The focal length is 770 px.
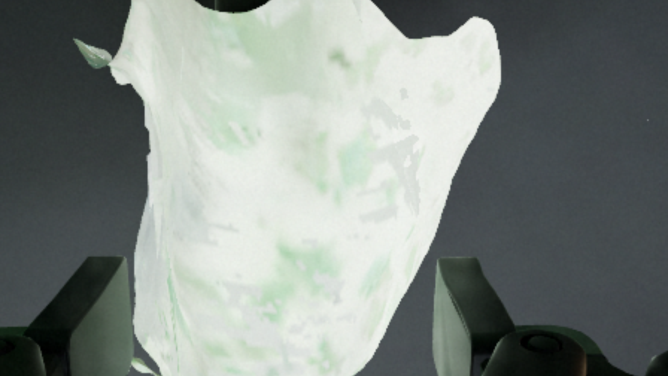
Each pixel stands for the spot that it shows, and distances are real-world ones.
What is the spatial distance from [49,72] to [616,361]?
307 millimetres

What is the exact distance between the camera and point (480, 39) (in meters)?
0.200

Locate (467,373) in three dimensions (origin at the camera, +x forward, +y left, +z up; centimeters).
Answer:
(11.1, -1.9, -2.7)

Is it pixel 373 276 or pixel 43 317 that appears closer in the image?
pixel 43 317

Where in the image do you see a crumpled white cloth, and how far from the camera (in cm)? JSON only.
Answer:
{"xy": [288, 224], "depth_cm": 17.5}

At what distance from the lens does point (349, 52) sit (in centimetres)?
16.9

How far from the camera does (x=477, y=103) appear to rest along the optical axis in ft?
0.706

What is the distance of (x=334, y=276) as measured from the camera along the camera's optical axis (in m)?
0.181

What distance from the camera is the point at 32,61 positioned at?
348 mm

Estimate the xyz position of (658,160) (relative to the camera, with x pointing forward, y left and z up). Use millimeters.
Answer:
(362, -151, 13)

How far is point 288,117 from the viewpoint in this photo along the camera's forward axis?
0.549 ft

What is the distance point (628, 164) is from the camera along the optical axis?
362 millimetres

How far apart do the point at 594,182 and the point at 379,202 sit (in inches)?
8.31

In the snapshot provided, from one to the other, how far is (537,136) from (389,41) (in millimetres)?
201

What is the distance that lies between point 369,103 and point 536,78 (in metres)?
0.195

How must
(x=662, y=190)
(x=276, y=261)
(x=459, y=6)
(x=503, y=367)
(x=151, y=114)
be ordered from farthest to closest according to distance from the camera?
(x=662, y=190)
(x=459, y=6)
(x=151, y=114)
(x=276, y=261)
(x=503, y=367)

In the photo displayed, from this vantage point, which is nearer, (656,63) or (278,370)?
(278,370)

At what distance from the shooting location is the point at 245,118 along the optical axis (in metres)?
0.169
